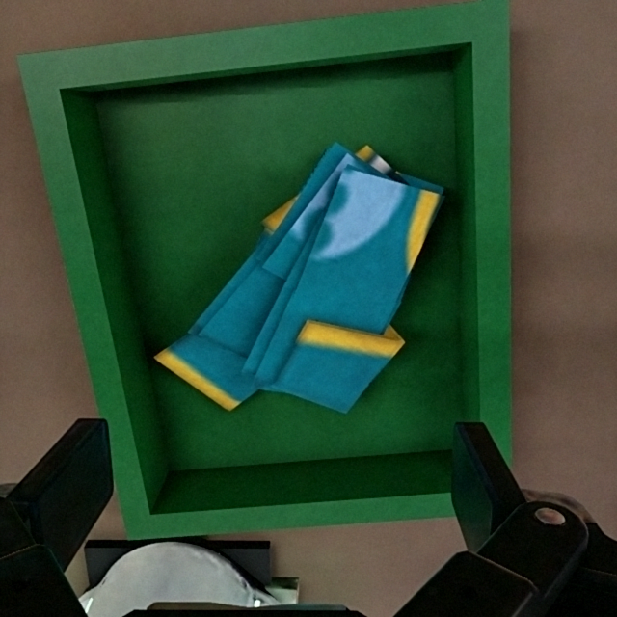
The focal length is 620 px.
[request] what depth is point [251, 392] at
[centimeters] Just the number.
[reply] 48.5
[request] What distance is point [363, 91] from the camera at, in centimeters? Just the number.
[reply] 43.4
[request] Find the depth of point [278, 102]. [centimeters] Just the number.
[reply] 43.8
